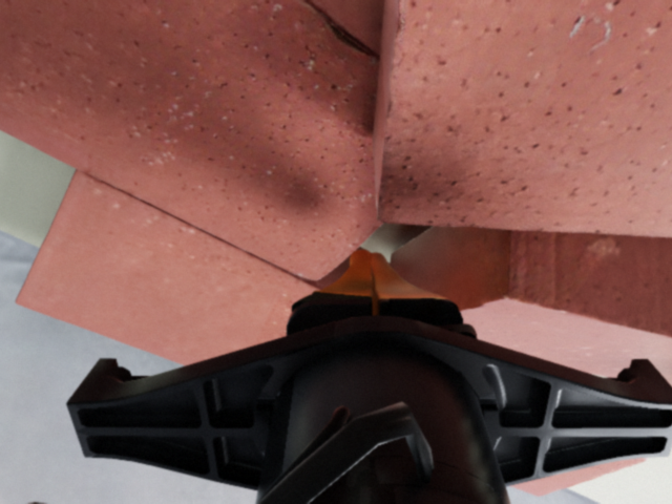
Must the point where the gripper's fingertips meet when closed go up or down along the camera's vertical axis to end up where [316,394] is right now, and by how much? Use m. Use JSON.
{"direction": "down", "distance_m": 0.021}

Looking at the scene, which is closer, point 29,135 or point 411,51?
point 411,51

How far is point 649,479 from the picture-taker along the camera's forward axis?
0.570 meters

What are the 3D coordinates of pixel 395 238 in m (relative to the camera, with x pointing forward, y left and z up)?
(0.312, -0.037, 0.008)

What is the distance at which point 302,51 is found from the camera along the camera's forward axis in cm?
18.0

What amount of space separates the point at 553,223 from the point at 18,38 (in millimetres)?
198

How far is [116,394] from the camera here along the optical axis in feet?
0.443

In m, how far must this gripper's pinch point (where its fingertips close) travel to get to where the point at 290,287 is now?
0.066

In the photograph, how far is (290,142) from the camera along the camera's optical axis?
20.7cm

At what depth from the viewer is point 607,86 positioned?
132 mm

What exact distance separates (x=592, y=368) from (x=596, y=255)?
0.439 ft

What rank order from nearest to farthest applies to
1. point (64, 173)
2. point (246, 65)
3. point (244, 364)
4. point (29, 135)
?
1. point (244, 364)
2. point (246, 65)
3. point (29, 135)
4. point (64, 173)

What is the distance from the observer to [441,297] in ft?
0.487

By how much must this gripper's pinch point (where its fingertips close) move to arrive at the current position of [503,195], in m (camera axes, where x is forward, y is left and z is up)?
(-0.059, -0.040, 0.029)

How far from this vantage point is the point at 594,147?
0.476ft

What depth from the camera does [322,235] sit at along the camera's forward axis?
0.244 m

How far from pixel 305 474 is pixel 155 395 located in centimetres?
7.3

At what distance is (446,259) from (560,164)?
0.090m

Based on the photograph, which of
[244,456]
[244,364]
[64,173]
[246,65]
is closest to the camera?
[244,364]

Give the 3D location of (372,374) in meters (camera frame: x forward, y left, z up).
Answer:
(0.114, -0.008, -0.028)

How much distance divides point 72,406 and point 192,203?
0.382 ft

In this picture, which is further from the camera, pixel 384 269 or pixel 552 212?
pixel 384 269

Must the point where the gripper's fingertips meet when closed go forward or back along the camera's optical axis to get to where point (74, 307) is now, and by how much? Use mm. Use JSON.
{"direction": "forward", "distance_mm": 73}

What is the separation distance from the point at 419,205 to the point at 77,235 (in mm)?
176

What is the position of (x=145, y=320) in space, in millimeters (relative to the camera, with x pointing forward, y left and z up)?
(298, 111, -40)

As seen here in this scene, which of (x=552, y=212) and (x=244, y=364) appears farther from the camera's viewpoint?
(x=552, y=212)

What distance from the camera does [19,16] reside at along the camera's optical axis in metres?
0.176
